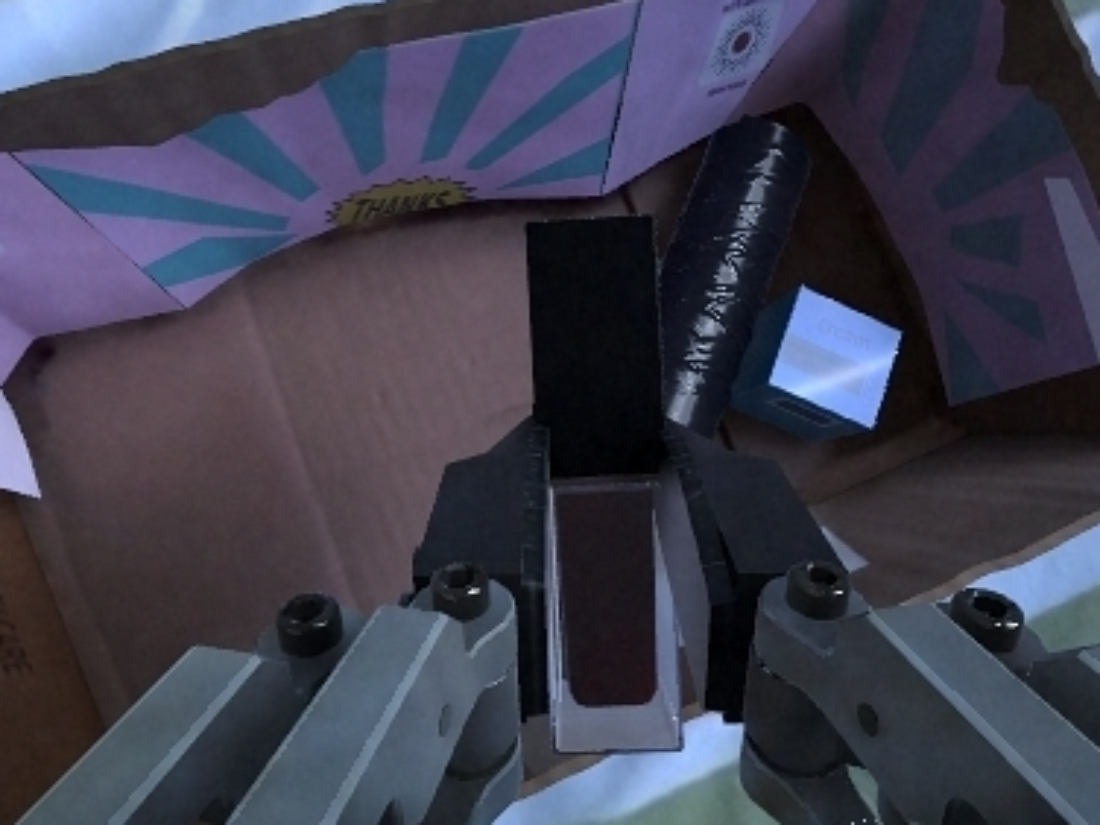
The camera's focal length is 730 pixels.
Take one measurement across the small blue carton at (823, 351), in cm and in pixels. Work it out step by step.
Physical span ≈ 4.8 cm
Opposite edges: (790, 431), (844, 304)
Apparent span = √((844 - 790)² + (431 - 304)²) = 138 px
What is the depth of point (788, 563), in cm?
7.5
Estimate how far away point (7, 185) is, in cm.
17.3
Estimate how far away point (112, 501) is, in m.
0.23
